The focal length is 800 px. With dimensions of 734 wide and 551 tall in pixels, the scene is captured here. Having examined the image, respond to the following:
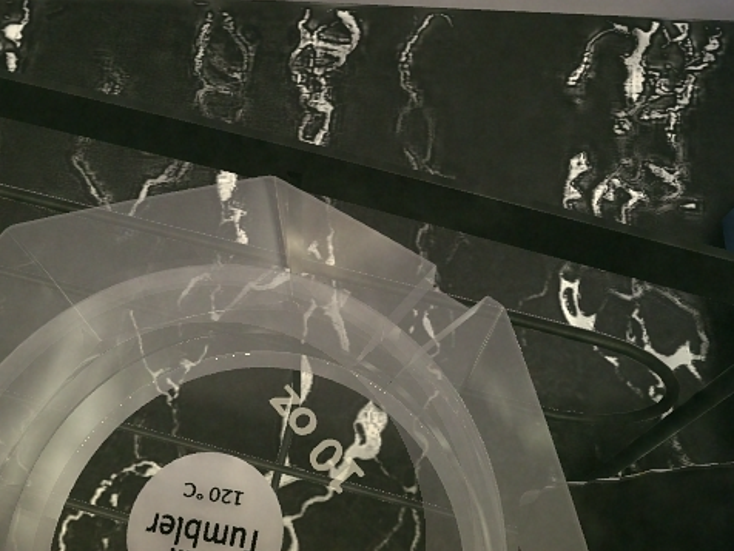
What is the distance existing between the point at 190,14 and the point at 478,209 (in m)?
0.24

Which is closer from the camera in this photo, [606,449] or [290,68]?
[606,449]

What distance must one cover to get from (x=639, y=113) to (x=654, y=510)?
297 millimetres

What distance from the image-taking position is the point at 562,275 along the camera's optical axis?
30.4 cm

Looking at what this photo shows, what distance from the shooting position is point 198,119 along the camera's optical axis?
14.0cm

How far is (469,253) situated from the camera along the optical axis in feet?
1.00

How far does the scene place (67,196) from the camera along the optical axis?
306mm

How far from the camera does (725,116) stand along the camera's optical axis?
334mm

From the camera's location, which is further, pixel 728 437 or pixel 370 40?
pixel 370 40

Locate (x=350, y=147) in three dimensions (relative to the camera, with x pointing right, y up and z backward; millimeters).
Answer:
(-7, 51, -321)

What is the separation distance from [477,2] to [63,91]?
279mm

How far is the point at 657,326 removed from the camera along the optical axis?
29.8cm

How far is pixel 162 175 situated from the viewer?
312 mm

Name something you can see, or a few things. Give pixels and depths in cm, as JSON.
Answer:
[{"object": "black wire dish rack", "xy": [606, 244], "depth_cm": 14.0}]

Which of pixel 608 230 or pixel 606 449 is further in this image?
pixel 606 449

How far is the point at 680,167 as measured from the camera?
32.4 centimetres

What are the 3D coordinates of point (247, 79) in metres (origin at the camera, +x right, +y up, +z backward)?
(-0.050, 0.081, -0.330)

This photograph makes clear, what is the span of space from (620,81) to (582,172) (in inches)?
1.88
